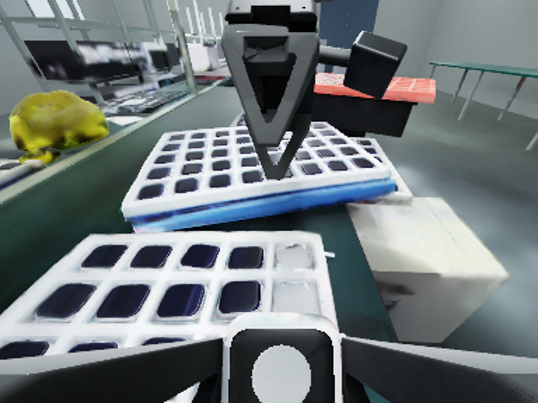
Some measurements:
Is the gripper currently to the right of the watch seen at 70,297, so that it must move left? yes
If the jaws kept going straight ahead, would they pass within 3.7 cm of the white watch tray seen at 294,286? yes
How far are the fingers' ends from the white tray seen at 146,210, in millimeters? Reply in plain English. Right now, the white tray seen at 146,210 is 326 mm from the gripper tips.
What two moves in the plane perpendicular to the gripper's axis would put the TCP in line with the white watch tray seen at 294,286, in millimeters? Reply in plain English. The alignment correction needed for the white watch tray seen at 294,286 in the gripper frame is 10 mm right and 13 mm down.
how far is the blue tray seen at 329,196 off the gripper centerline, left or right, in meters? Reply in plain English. Lining my fingers up with the blue tray seen at 329,196 takes a sideways move of 0.079 m right.
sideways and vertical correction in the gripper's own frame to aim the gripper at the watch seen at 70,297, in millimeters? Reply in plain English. The in-plane displacement from the gripper axis to the watch seen at 70,297 amounts to 224 mm left and 17 mm down.
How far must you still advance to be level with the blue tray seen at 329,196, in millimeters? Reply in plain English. For the fingertips to be even with the blue tray seen at 329,196, the arm must advance 287 mm.
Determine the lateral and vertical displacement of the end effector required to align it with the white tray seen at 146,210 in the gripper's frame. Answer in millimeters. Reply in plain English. In the gripper frame, pointing the fingers straight at the white tray seen at 146,210 calls for a shift of 217 mm left and 84 mm up.
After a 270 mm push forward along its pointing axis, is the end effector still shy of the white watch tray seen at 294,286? no
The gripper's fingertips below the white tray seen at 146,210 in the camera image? Yes.
